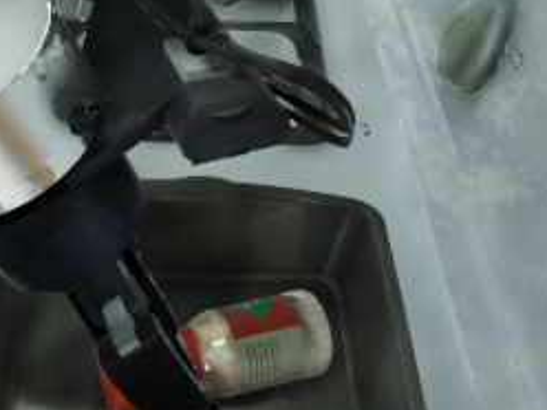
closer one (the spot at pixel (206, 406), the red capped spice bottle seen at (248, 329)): the spot at pixel (206, 406)
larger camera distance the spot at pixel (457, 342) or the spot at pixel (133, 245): the spot at pixel (457, 342)
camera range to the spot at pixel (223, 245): 635 mm
